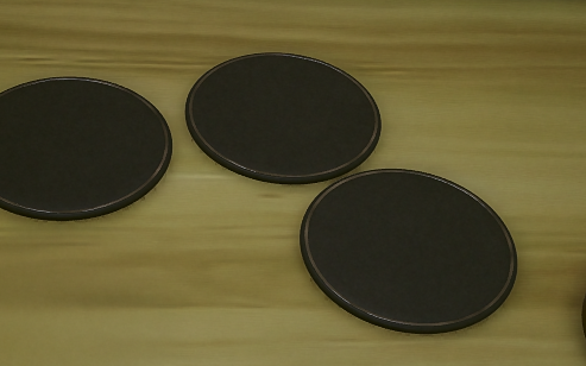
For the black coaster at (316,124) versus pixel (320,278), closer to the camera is pixel (320,278).
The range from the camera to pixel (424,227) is 55.0 cm.
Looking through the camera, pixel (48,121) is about 57.9 cm away.
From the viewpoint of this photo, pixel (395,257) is 53.3 cm away.
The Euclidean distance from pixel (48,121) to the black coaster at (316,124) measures 14.7 cm.
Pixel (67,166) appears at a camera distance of 55.6 cm.
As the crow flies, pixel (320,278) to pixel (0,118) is 19.8 cm.
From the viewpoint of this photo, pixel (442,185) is 57.4 cm away.
